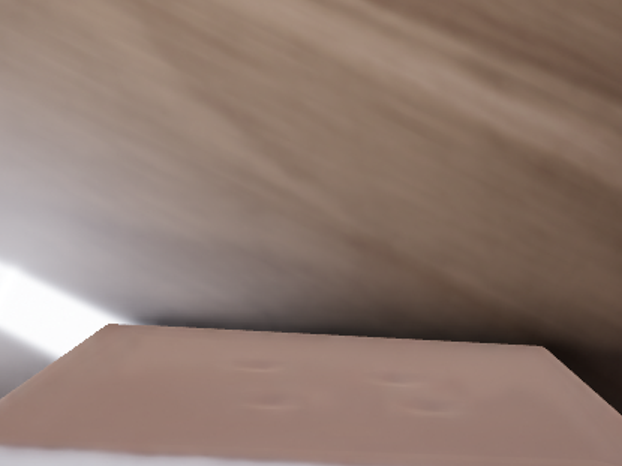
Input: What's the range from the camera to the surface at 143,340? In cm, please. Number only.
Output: 10.9
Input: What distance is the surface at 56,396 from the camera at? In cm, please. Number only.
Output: 8.2
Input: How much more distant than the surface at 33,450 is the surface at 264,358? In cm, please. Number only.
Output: 3.5
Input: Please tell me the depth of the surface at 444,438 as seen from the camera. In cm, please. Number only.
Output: 7.6
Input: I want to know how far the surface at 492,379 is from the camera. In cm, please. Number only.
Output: 9.8
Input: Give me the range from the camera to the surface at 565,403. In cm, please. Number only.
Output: 8.8
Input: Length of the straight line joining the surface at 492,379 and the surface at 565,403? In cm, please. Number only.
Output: 1.0
